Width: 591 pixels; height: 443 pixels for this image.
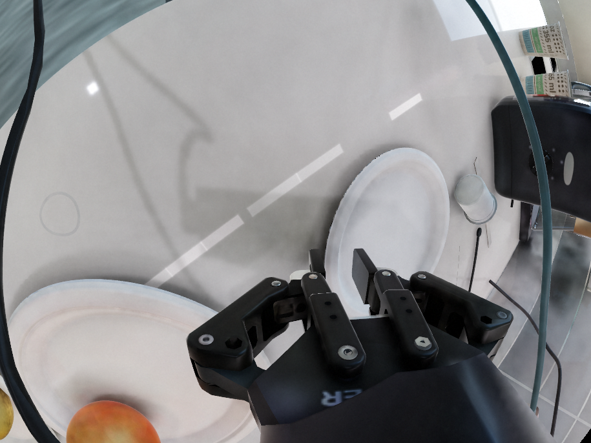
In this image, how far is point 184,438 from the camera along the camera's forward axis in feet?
0.563

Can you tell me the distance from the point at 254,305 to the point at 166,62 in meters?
0.133

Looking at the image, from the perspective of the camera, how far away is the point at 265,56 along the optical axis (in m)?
0.133

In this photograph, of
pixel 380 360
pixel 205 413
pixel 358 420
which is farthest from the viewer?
pixel 205 413

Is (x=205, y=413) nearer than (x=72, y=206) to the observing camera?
No

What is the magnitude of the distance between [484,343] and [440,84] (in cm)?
23.8

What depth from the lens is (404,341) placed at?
0.072 metres

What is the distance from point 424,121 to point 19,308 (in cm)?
33.9

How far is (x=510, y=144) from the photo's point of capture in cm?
25.0

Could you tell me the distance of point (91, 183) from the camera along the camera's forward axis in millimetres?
109

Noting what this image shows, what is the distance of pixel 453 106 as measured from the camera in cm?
22.1

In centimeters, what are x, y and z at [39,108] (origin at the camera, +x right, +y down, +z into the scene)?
(-14.3, -6.2, 8.2)

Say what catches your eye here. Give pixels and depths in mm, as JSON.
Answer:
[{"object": "plate", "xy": [175, 295], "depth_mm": 130}, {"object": "power cable", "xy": [540, 340], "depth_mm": 138}, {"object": "patterned paper cup", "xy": [528, 48], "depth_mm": 303}]

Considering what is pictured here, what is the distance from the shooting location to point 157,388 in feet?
0.494

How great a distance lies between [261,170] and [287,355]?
10.8 centimetres

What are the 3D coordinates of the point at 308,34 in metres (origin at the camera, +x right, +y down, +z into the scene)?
(0.010, -0.124, 0.140)

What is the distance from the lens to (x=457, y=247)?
285 mm

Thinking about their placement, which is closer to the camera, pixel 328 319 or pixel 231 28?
pixel 328 319
